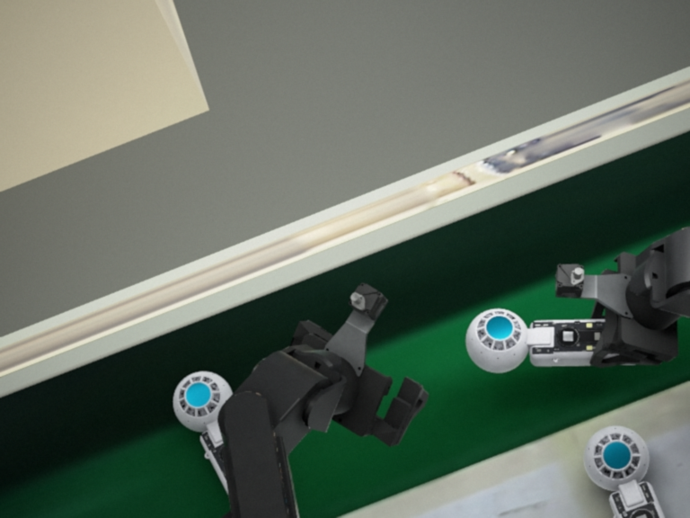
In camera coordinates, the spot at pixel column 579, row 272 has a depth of 1.84 m.
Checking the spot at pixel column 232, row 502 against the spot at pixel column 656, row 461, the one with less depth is the spot at pixel column 232, row 502.
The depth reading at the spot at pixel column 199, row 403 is 2.07 m.
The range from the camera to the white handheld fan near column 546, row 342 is 1.96 m.
